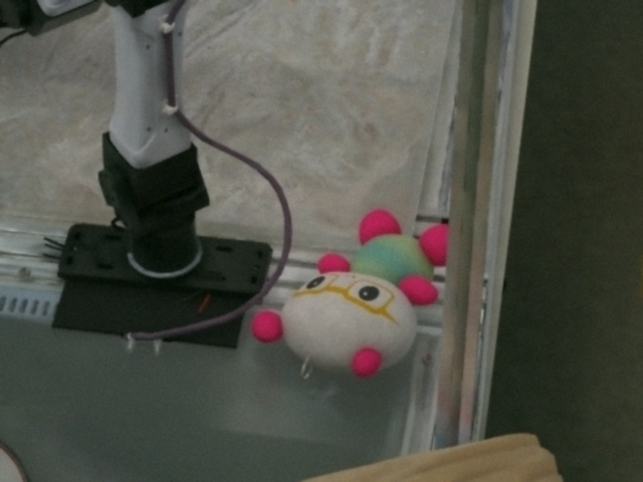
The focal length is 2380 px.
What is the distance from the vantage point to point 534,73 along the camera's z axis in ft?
12.146

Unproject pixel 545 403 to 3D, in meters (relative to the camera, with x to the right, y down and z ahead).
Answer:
(0.302, 0.219, 3.211)

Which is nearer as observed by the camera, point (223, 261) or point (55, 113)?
point (223, 261)

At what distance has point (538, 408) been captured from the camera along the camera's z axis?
10.513ft

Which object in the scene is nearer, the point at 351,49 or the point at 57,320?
the point at 57,320

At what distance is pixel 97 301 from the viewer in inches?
88.89

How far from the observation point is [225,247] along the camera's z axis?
229.9 centimetres

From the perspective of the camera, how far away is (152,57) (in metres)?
2.083

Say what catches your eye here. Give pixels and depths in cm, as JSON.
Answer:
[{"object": "plush toy", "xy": [379, 317], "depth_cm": 214.1}]

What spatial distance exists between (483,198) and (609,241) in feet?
5.434

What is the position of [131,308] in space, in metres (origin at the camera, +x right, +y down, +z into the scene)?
(-0.180, 0.064, 2.252)

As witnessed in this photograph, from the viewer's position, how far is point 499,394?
3.222 meters

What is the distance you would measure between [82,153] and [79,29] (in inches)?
7.81

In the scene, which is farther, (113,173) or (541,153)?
(541,153)

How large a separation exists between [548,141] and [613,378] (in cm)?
48.7

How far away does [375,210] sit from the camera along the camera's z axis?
2.276m

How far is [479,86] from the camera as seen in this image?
173.8cm

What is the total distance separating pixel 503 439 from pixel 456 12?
810 millimetres
